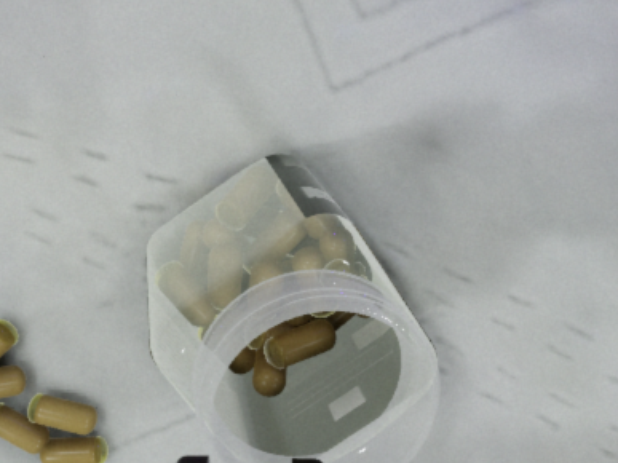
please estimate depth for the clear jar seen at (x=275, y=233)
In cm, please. 21.3 centimeters
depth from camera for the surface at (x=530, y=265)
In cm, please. 28.7 centimeters
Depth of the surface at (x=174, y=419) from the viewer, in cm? 30.5 centimeters
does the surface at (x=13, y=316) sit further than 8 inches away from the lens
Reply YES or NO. YES
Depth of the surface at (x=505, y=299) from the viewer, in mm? 294 millimeters
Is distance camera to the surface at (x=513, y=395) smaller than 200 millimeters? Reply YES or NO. NO
